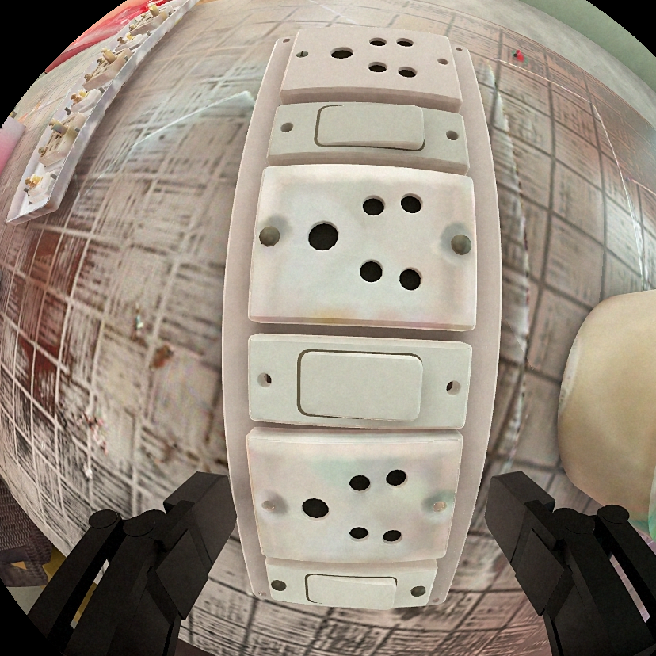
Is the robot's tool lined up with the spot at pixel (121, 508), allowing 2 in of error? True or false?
False.
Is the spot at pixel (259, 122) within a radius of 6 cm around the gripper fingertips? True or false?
False.
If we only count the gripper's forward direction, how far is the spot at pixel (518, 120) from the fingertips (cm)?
3.7
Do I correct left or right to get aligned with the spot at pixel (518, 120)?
right
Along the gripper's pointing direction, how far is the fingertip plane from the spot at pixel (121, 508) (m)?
0.022
